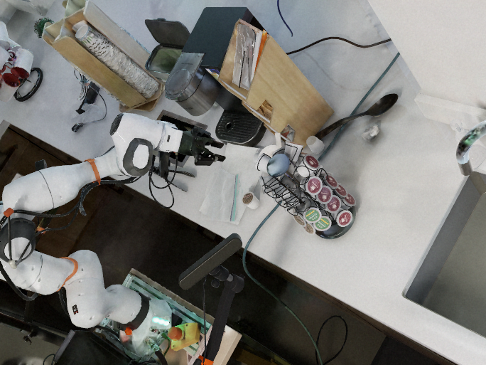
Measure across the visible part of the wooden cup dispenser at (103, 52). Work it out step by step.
True size: about 48.4 cm
Endpoints: (64, 16), (156, 103)
Size in pixels = sqrt((156 - 64)^2 + (103 - 16)^2) = 127 px
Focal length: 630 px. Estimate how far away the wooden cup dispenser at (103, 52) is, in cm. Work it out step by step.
Depth = focal length * true size / size in pixels = 630 * 48.4 / 127 = 240.1 cm
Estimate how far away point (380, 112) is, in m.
1.96
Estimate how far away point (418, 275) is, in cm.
172.9
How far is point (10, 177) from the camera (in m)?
3.37
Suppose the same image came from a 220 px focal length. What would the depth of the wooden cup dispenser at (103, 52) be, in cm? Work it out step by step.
Depth = focal length * true size / size in pixels = 220 * 48.4 / 127 = 83.8 cm
